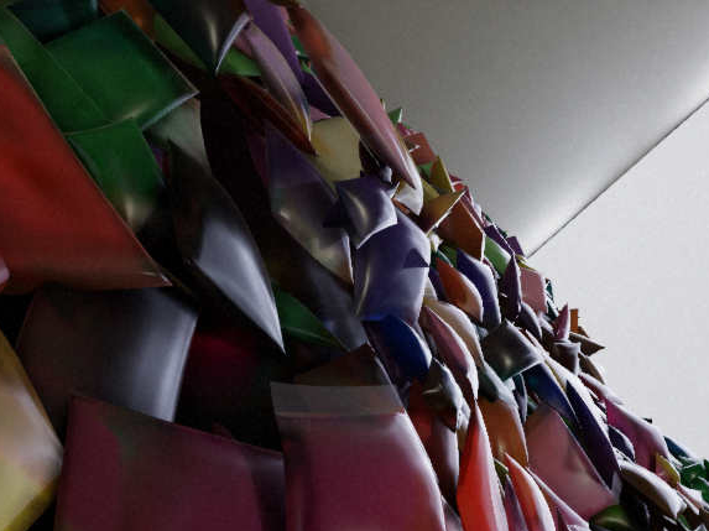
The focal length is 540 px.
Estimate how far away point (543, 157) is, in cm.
168.9
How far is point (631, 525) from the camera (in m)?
0.335
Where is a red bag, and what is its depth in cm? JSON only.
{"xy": [51, 219], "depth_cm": 13.1}
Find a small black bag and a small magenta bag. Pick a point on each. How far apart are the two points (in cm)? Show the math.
Small black bag: pixel (207, 250), depth ≈ 15.8 cm
Small magenta bag: pixel (339, 437), depth ≈ 15.1 cm
Gap in the image plane ≈ 6.6 cm
Depth gap = 15.8 - 15.1 = 0.7 cm
Straight-line distance = √(gap in the image plane² + depth gap²) = √(6.6² + 0.7²) = 6.6 cm
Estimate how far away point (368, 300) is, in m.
0.222
